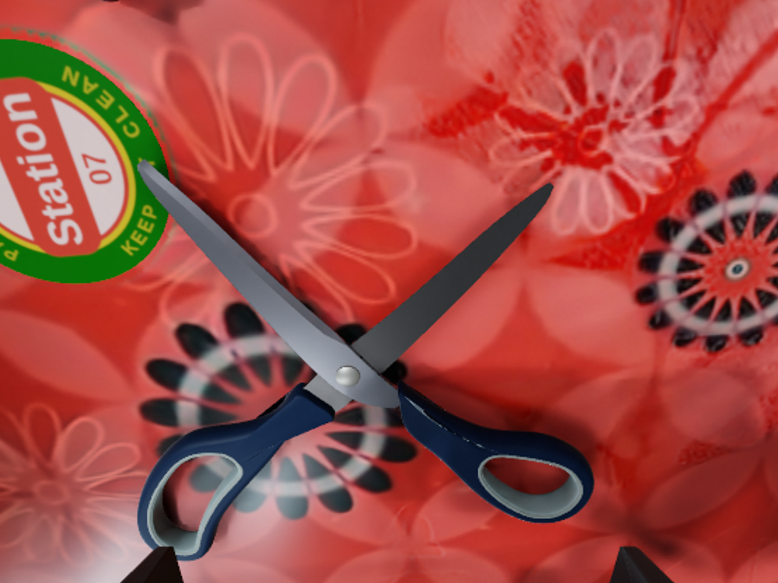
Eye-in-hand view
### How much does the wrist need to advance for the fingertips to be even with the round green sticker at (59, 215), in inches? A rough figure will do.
3

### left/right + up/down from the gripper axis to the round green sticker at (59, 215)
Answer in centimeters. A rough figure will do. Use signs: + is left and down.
(+10, -5)

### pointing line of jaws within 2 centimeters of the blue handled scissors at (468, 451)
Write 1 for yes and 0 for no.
0

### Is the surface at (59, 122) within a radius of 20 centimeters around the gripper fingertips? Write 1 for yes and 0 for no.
1

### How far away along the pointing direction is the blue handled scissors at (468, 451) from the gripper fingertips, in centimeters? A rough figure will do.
7

